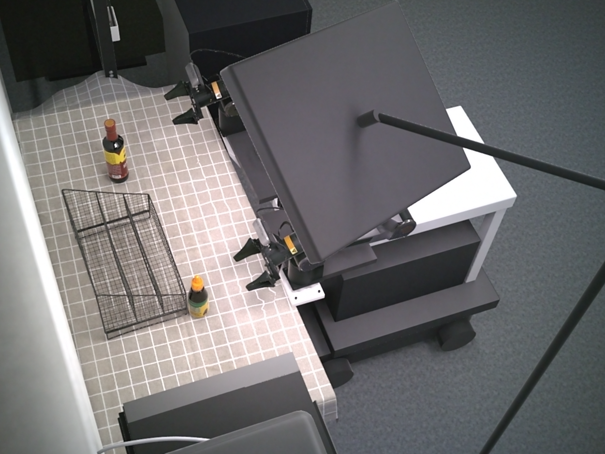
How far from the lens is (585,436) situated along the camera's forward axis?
308.0cm

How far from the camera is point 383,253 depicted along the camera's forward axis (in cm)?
282.9

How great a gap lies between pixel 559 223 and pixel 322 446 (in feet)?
7.96

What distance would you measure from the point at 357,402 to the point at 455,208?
0.86 metres

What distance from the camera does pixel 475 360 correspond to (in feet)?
10.57

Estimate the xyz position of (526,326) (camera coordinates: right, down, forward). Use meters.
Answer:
(0.858, 0.383, 3.319)

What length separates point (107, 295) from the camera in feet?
7.09

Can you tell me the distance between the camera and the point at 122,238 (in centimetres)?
253.2

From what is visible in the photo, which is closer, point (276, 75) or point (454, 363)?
point (276, 75)

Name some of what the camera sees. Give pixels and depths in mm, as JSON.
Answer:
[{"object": "black wire rack", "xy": [80, 244], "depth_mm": 2229}, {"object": "dark seasoning bottle", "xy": [118, 153], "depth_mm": 2529}]

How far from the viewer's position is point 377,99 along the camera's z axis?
1504mm

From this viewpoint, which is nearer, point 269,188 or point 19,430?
point 19,430

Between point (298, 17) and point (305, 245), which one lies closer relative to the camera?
point (305, 245)

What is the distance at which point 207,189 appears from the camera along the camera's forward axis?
2656mm

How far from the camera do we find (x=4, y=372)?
1.238ft

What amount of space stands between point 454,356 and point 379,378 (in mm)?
302

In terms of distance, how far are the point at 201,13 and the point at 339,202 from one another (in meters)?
1.94

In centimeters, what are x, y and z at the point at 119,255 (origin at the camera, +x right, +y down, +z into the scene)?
(-52.8, 8.2, 249.9)
